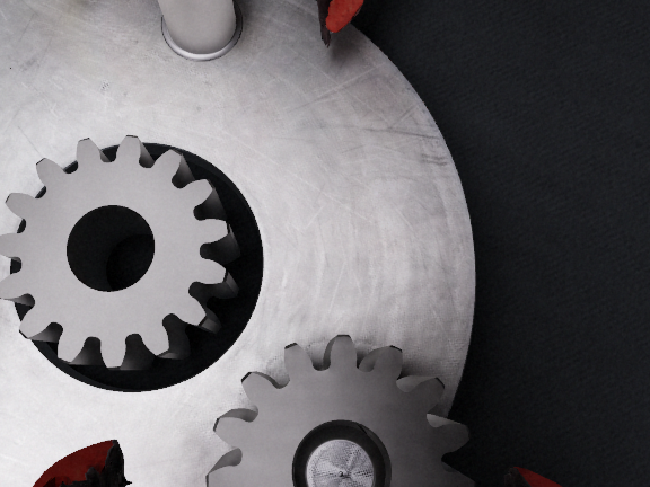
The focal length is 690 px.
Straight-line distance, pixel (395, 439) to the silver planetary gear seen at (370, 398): 0.007m.
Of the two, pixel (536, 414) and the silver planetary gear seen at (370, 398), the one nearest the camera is the silver planetary gear seen at (370, 398).
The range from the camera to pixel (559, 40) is 0.159m.
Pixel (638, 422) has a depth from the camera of 0.145m.
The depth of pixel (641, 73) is 0.159m.
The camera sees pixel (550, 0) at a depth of 0.161m.
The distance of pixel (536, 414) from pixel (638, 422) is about 0.021m.
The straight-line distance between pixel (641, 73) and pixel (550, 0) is 0.027m.
